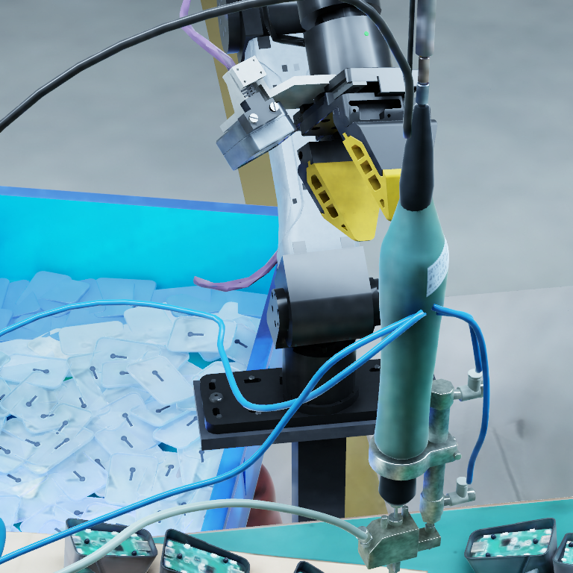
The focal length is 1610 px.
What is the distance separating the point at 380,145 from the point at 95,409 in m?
0.799

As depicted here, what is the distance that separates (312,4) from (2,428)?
80.2 centimetres

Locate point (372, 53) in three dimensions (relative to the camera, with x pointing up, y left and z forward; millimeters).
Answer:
(157, -58, 1082)

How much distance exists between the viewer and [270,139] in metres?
1.054

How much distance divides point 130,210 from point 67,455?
34.2 cm

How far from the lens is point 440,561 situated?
48.90 inches

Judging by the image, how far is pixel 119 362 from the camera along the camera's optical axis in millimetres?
1821

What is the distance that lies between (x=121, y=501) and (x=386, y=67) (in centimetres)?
73.5

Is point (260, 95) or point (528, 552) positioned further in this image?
point (528, 552)

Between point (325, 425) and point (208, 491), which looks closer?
point (325, 425)

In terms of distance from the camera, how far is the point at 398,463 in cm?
101.2

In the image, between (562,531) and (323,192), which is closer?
(323,192)

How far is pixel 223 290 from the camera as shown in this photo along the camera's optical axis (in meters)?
1.339

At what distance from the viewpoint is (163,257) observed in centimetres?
193.7

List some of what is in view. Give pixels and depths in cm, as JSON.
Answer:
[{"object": "translucent rounded plate", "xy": [49, 379], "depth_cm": 179.5}]

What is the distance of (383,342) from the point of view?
3.050 feet

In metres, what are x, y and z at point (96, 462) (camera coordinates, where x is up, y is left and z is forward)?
(-0.186, 0.201, 1.698)

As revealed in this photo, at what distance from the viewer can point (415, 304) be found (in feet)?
3.071
